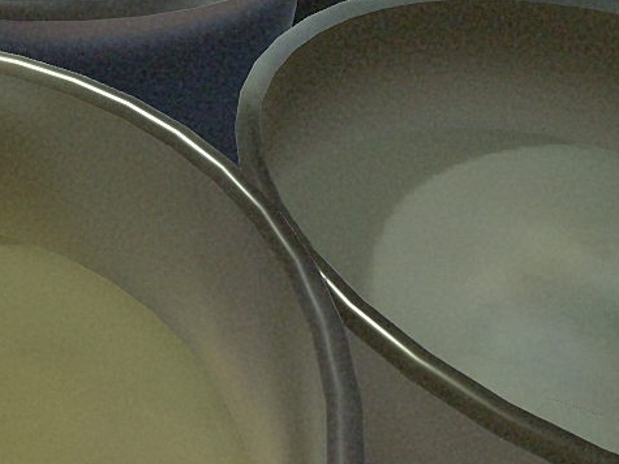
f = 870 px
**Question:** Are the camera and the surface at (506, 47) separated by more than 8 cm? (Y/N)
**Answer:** Y

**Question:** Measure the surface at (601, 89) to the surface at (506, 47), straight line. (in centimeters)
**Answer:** roughly 2.2 cm

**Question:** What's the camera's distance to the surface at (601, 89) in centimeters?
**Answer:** roughly 17.8 cm

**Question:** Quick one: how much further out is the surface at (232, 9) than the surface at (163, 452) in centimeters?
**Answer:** roughly 4.2 cm

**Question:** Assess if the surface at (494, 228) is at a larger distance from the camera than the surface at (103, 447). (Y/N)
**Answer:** Y

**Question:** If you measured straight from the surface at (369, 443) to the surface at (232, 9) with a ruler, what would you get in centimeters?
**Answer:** roughly 8.1 cm

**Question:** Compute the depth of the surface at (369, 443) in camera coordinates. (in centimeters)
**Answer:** roughly 10.1 cm

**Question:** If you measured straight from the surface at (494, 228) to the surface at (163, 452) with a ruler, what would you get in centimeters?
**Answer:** roughly 7.7 cm

